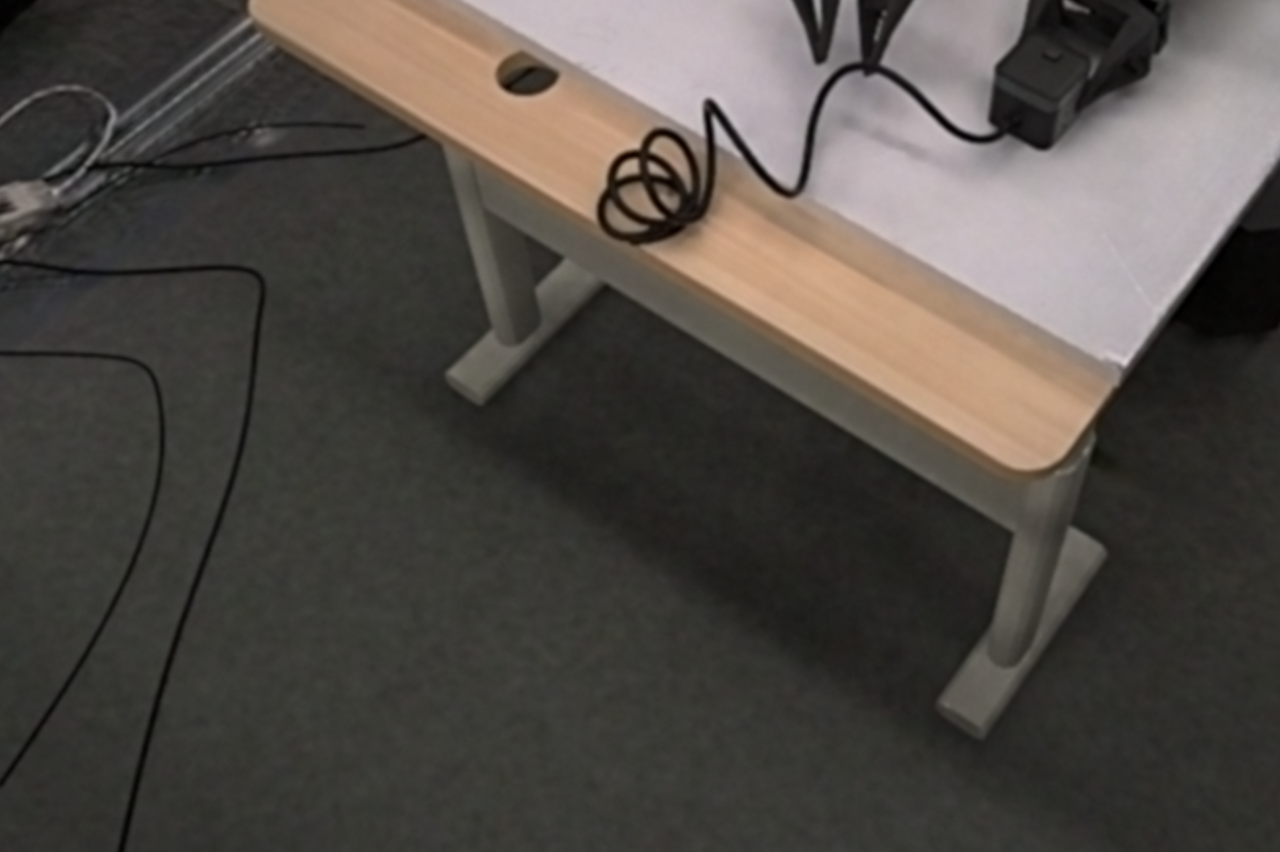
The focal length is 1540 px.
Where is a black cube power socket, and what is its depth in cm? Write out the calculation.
Pixel: (1019, 81)
Edges: (1014, 137), (1061, 43)
Size in the image = sqrt((1061 - 1014)^2 + (137 - 43)^2) = 105 px
Real size: about 8.0 cm
Depth = focal length * real size / size in the image = 1540 * 8.0 / 105 = 117.3 cm
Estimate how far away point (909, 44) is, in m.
1.277
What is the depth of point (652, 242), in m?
1.168
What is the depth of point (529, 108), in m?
1.250
